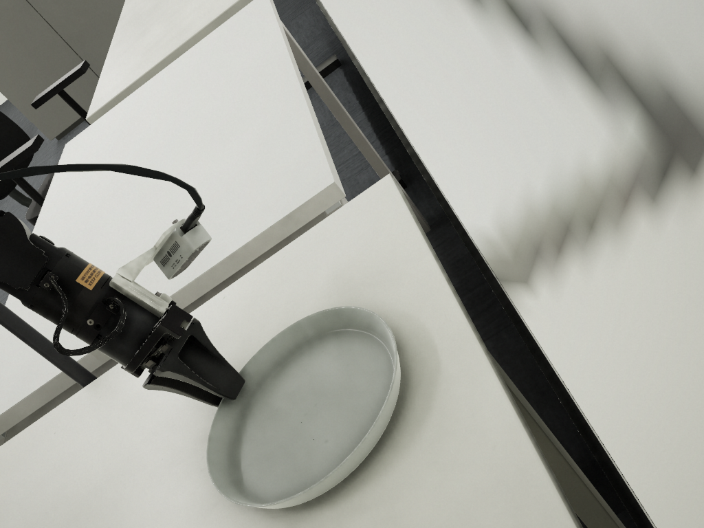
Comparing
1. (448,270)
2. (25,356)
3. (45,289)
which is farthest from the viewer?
(448,270)

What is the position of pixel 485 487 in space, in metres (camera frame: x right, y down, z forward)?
(0.082, 0.138, 0.464)

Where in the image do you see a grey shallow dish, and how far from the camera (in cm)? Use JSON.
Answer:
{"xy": [322, 402], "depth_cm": 60.1}

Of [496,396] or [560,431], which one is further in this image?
[560,431]

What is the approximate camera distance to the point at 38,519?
73.6 centimetres

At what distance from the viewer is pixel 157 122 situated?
1.451m

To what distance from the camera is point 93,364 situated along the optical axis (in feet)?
3.035

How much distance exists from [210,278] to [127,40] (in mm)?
1679

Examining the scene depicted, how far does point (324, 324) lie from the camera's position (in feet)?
2.161

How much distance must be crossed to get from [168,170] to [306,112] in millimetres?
298

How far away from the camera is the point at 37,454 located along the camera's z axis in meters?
0.827

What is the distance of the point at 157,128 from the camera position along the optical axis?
4.682 feet

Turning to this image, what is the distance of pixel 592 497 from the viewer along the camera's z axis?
798 mm

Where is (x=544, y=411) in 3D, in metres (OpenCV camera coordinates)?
(0.360, 0.276, 1.404)

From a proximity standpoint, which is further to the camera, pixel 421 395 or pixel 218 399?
pixel 218 399

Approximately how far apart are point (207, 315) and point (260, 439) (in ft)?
0.782

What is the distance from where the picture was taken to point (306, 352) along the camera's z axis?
2.165 ft

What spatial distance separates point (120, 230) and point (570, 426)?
33.30 inches
